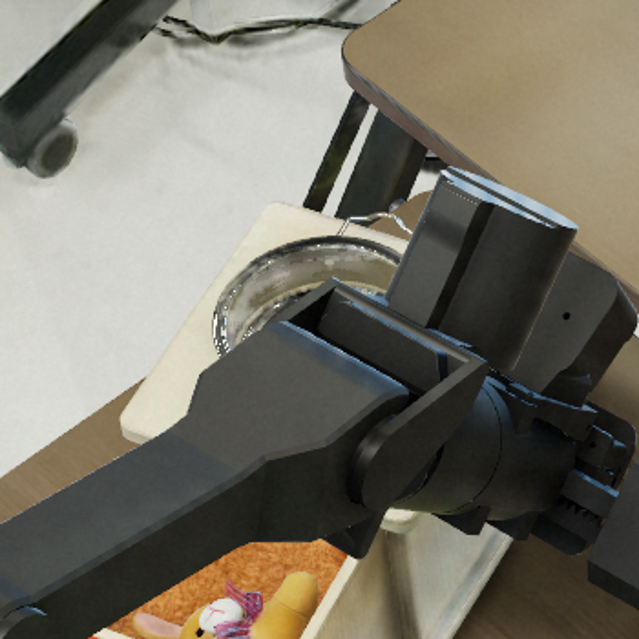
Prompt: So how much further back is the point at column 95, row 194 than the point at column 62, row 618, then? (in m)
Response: 1.7 m

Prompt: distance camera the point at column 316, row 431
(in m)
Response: 1.4 m

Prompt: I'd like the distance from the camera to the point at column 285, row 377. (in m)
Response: 1.5 m

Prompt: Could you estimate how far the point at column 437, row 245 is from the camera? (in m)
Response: 1.5 m

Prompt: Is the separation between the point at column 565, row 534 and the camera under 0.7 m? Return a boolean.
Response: False

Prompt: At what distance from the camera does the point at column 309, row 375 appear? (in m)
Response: 1.5 m

